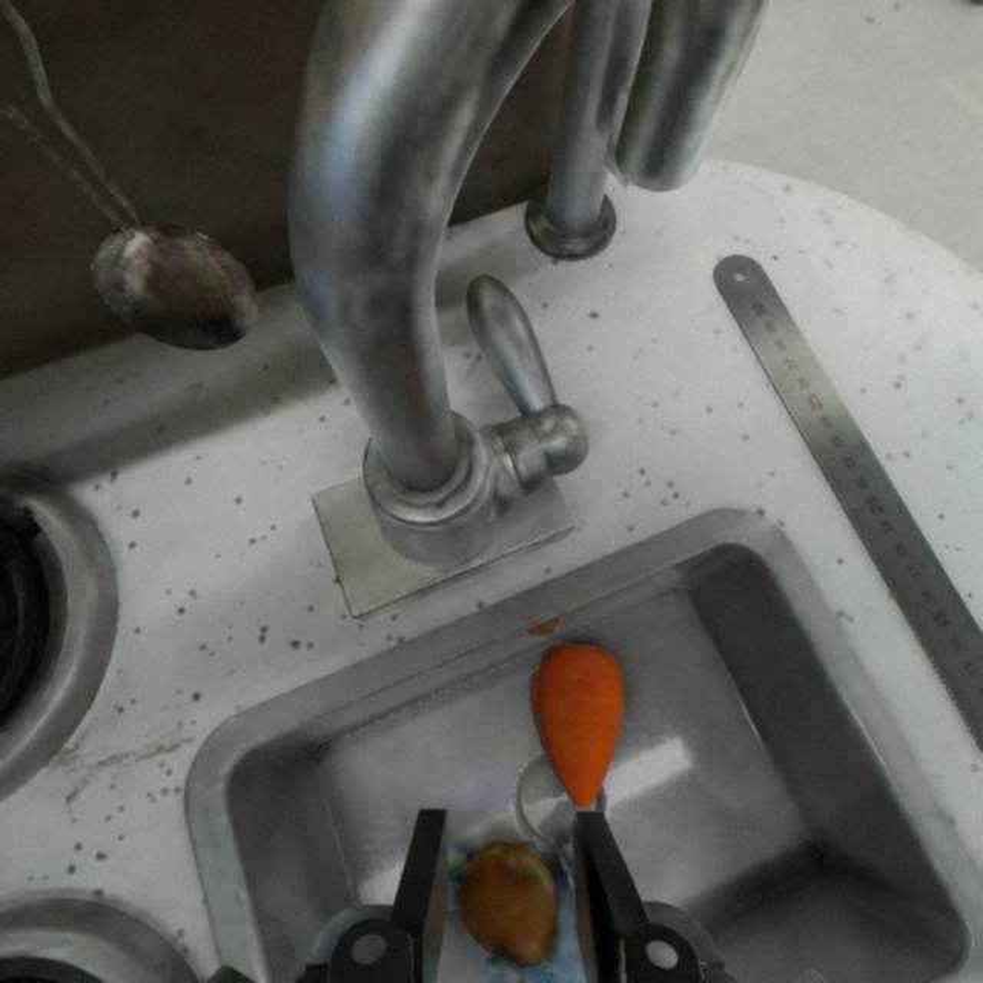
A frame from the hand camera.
What's the distance between the metal ruler at (939, 639) and the faucet at (427, 94) in meters? Tell me briefly. Just about 0.258 m.
Would the orange toy food at (569, 713) go between two walls 0.07 m apart? Yes
Which sits in front relative to the camera, the tap lever at (547, 426) or the orange toy food at (569, 713)? Answer in a sentence. It looks like the tap lever is nearer.
Camera distance of the hanging utensil at (148, 260) in meters? Tell me briefly. Maybe 0.144 m.
The orange toy food at (569, 713) length in meters? Tell me briefly. Probably 0.072 m.
